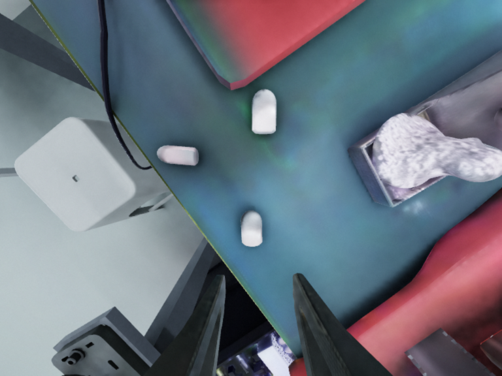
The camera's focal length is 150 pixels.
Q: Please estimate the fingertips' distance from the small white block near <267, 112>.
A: Approx. 124 mm
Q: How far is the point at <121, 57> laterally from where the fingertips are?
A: Left by 116 mm
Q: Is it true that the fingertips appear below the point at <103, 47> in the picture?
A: Yes
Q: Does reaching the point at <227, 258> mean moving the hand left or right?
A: Left
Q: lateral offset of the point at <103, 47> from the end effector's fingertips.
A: Left by 115 mm
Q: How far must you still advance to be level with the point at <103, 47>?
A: Approx. 81 mm
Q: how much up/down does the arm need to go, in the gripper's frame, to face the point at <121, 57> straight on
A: Up by 142 mm
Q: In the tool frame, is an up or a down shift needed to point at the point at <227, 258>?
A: Down
